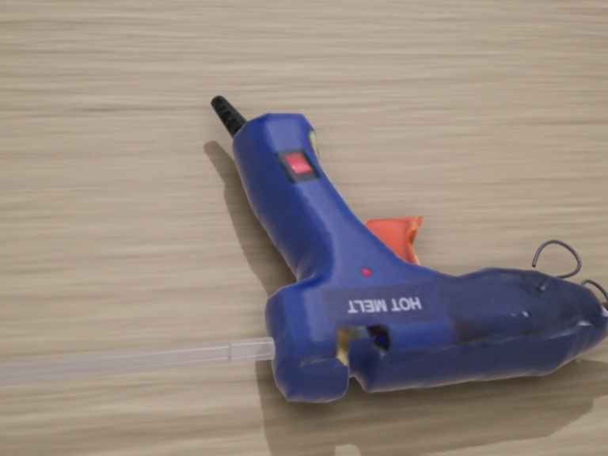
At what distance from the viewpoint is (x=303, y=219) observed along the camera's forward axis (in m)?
0.33

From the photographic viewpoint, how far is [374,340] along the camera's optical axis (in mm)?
299

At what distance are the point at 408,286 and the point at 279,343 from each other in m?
0.05

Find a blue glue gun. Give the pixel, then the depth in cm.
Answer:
(507, 321), 30.9 cm

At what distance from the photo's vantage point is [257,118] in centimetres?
35.3

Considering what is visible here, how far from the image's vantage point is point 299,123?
1.159ft

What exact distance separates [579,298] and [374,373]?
0.08 metres

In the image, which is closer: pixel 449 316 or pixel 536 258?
pixel 449 316

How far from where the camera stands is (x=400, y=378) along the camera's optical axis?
303 mm

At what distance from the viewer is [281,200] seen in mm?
333

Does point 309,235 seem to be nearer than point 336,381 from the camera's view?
No

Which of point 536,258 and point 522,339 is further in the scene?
point 536,258

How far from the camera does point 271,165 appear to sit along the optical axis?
338 millimetres

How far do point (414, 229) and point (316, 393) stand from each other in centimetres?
7.9

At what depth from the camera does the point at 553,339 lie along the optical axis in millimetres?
312

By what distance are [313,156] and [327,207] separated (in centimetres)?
2.6

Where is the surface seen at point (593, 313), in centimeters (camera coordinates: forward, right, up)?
(31.9, 9.8, -2.9)

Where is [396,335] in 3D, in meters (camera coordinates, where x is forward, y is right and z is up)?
(0.298, 0.029, -0.034)
